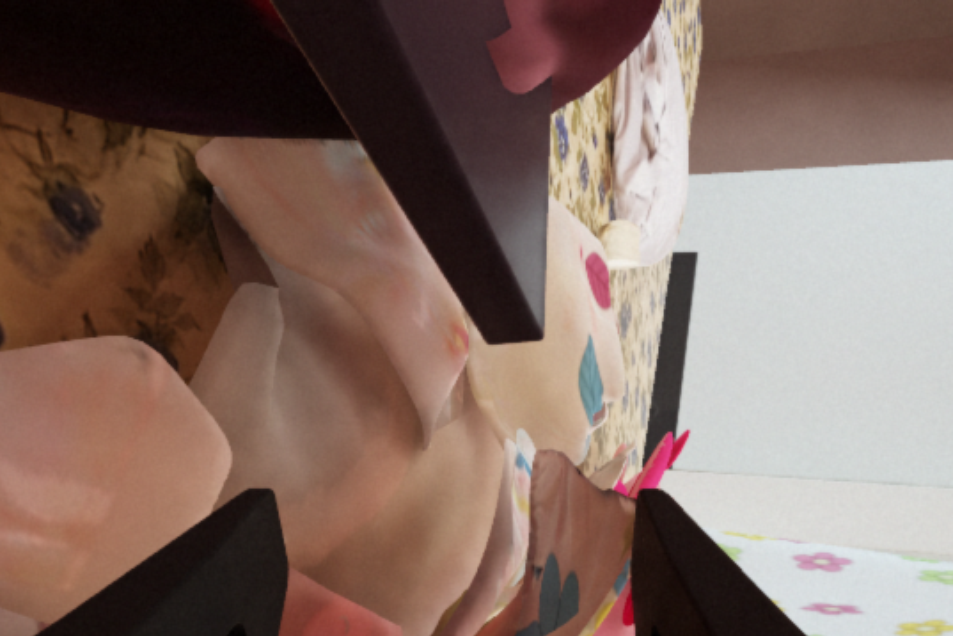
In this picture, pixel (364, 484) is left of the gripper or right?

Confirmed: left.

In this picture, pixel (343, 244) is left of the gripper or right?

Confirmed: left.

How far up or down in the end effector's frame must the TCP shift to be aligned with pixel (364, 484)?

It's 3.1 in down.

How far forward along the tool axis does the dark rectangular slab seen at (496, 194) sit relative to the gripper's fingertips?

2.1 in from the fingertips.

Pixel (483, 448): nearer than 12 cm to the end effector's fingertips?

no

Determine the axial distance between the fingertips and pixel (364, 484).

Pixel (364, 484) is 4.0 in ahead.

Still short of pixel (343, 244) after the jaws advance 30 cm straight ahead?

no

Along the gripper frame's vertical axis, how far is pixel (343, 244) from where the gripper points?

Move 0.7 in down.

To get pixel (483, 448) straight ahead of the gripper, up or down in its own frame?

It's down.

